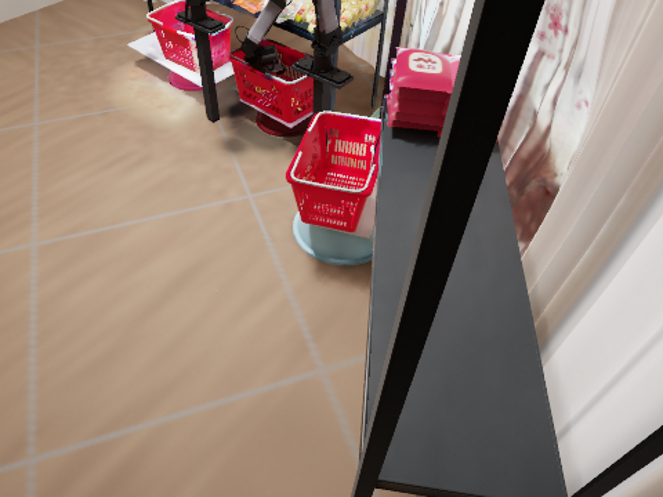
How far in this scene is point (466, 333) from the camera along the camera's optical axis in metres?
1.053

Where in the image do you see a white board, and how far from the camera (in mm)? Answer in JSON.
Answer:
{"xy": [151, 42], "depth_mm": 2519}

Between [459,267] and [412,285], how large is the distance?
74.4 cm

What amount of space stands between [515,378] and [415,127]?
77.7 cm

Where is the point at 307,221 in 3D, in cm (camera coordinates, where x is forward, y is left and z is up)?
(165.4, 8.0, 8.8)

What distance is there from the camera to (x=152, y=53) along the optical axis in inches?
96.38

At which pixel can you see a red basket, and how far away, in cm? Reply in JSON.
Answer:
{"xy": [321, 193], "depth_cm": 151.5}

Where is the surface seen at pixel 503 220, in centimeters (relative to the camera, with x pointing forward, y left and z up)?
(128.4, -42.2, 7.0)

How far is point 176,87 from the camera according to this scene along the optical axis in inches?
97.30

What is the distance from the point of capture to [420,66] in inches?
55.42

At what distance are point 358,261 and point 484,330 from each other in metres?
0.732

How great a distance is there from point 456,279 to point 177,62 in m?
1.853

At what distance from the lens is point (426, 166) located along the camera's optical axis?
141.6 cm

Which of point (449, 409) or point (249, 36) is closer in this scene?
point (449, 409)

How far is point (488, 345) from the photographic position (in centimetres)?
103.6

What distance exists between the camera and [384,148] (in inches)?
57.61

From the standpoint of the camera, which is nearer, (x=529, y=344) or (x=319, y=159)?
(x=529, y=344)

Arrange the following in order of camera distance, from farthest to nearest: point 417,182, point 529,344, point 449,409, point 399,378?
point 417,182
point 529,344
point 449,409
point 399,378

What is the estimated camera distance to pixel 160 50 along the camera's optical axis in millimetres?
2467
